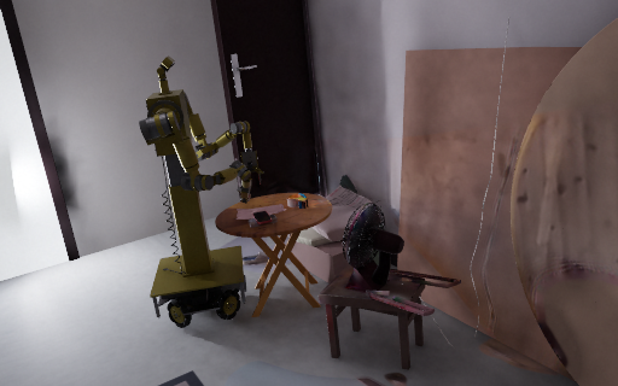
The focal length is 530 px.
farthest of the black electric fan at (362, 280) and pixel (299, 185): Pixel (299, 185)
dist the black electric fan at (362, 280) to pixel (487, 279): 63 centimetres
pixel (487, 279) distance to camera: 259 centimetres
